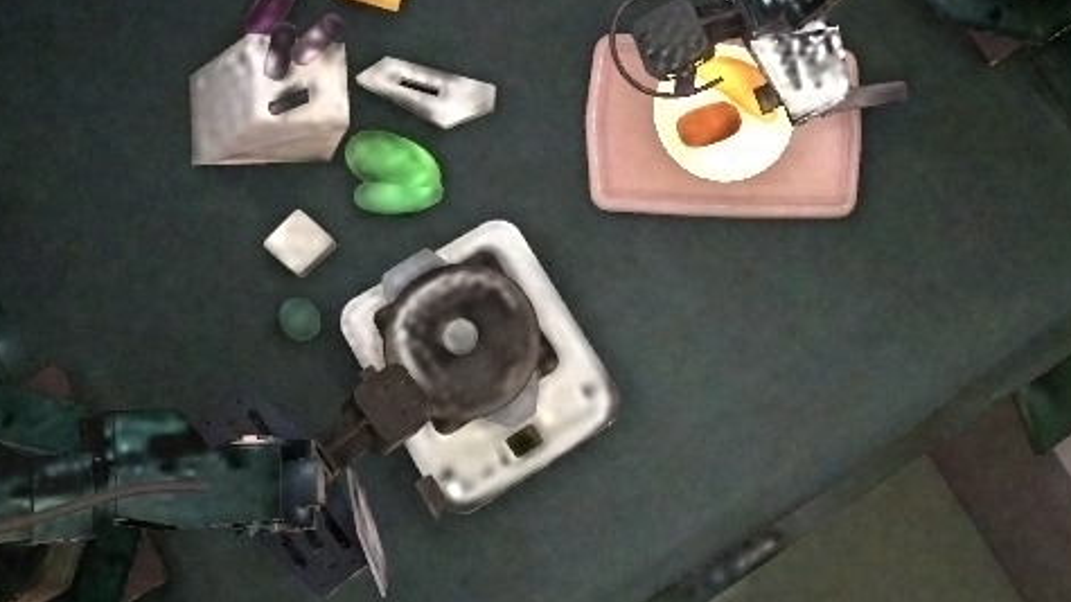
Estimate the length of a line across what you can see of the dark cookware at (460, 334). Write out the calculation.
Physical size ≈ 11.1 cm
Edges: (415, 284), (515, 394)
Size in pixels = sqrt((515 - 415)^2 + (394 - 284)^2) = 149 px
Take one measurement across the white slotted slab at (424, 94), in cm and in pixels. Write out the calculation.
Physical size ≈ 11.4 cm
Edges: (356, 76), (491, 112)
Size in pixels = sqrt((491 - 356)^2 + (112 - 76)^2) = 140 px
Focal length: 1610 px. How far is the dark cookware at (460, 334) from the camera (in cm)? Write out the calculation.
Depth = focal length * physical size / size in pixels = 1610 * 11.1 / 149 = 119.9 cm
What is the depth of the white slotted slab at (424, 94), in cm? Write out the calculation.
Depth = focal length * physical size / size in pixels = 1610 * 11.4 / 140 = 131.1 cm
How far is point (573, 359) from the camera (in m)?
1.240
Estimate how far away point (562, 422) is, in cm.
122.7
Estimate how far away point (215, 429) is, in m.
1.098
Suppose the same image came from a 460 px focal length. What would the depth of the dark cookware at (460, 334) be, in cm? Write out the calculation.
Depth = focal length * physical size / size in pixels = 460 * 11.1 / 149 = 34.3 cm
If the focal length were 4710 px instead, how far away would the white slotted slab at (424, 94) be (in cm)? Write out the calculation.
Depth = focal length * physical size / size in pixels = 4710 * 11.4 / 140 = 383.5 cm
